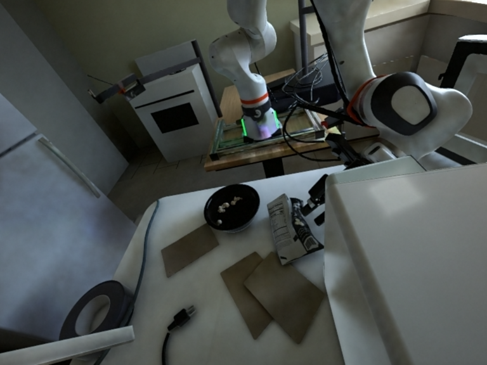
longest side of the brown card @ <171, 259>: 164 mm
distance from camera to the long white bar @ <25, 357>: 259 mm
Euclidean distance the brown card @ <171, 259> to the black bowl @ <238, 211>: 242 mm
depth to the black bowl @ <238, 211>: 650 mm
depth reading for the flat brown card @ <302, 304>: 416 mm
